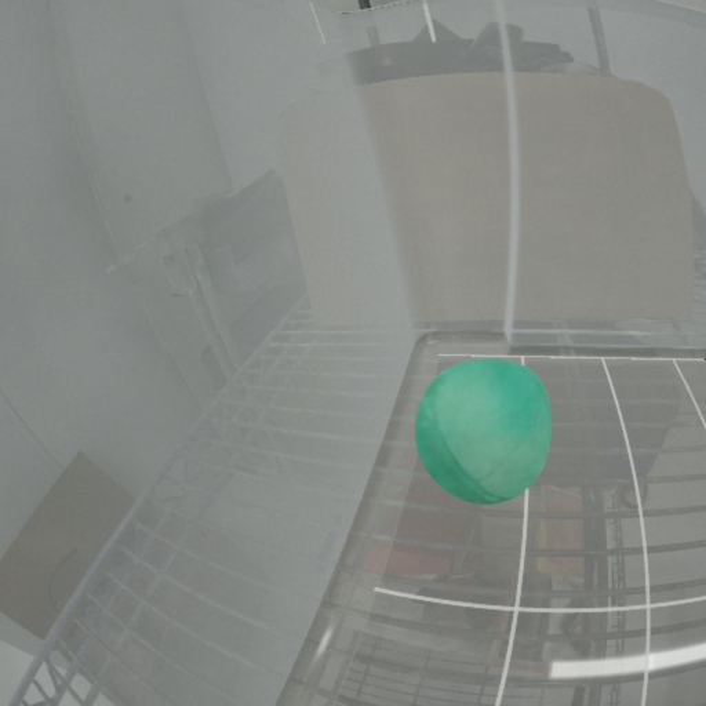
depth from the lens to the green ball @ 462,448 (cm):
12.4
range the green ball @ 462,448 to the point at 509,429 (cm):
1.9
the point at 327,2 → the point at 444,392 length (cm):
102.1
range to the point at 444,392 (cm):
13.5
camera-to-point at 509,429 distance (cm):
12.0
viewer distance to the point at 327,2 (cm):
59.6
